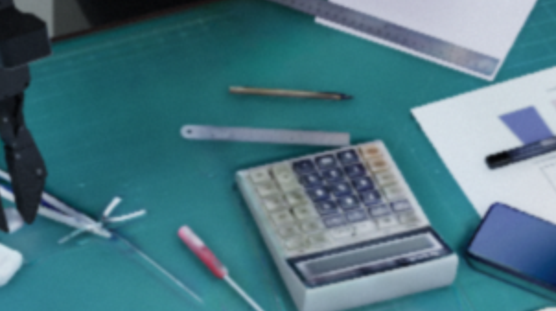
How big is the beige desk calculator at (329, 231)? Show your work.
Physical size ≈ 15.9 cm
Opposite edges: (267, 246), (421, 209)
Size in pixels = √((421 - 267)² + (246 - 209)²) = 158 px
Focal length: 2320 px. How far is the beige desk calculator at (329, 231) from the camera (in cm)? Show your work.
Depth = focal length × physical size / size in pixels = 2320 × 15.9 / 158 = 233.5 cm
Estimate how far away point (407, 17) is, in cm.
246.6
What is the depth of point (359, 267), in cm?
220.1
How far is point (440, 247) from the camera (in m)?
2.221
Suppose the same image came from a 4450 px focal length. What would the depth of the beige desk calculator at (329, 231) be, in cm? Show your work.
Depth = focal length × physical size / size in pixels = 4450 × 15.9 / 158 = 447.8 cm
